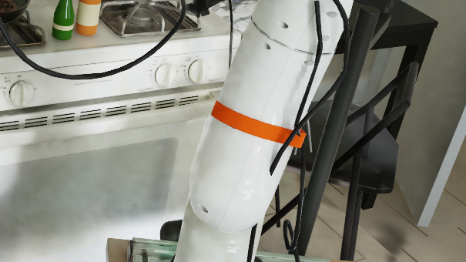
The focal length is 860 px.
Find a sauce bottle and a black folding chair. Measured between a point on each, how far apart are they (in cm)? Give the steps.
Sauce bottle: at (83, 26), depth ≈ 184.8 cm
Black folding chair: at (367, 150), depth ≈ 258.5 cm
Gap in the image plane ≈ 85.7 cm
Depth gap = 258.5 − 184.8 = 73.7 cm
Straight-line distance = √(gap in the image plane² + depth gap²) = √(85.7² + 73.7²) = 113.0 cm
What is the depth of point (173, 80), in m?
1.920
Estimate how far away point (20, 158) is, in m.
1.813
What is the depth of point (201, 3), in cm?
154.8
